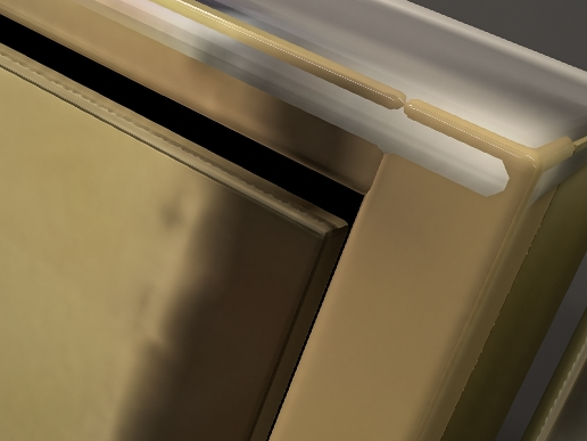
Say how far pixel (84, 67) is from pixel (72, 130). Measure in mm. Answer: About 60 millimetres.
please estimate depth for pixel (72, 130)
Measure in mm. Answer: About 161 millimetres.
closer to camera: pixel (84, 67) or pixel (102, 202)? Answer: Pixel (102, 202).
